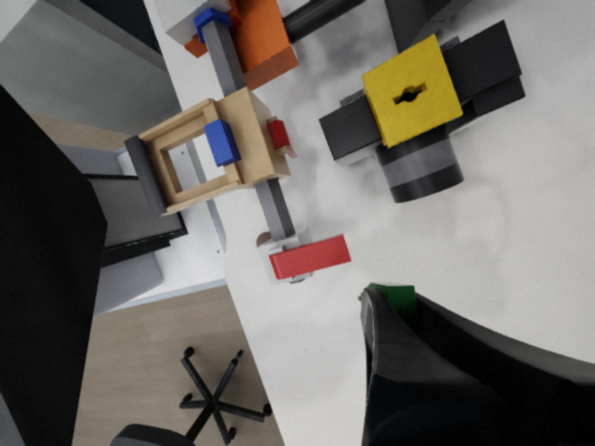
To be in line with the crossbar near (217, 37), the fingertips should slide 9.7 centimeters left.
In the wrist camera image, pointing straight at the crossbar near (217, 37) requires the gripper to move up.
Only counting the approach direction, the crossbar near (217, 37) is forward of the fingertip plane by 5.2 centimeters.
